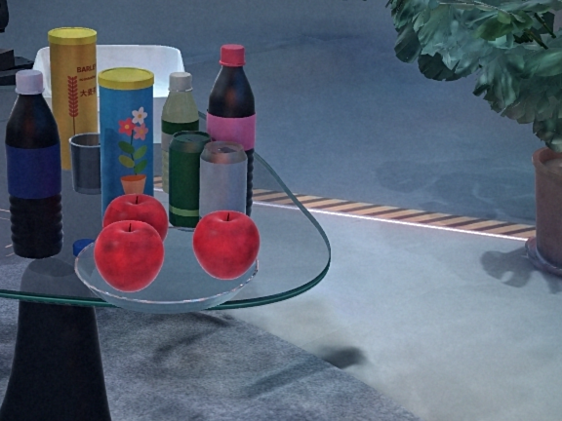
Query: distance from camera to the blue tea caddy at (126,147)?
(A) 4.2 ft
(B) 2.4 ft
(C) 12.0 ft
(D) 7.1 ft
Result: A
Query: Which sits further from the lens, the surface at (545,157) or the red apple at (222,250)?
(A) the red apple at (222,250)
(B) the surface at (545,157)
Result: B
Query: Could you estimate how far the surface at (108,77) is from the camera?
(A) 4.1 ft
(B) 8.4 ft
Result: A
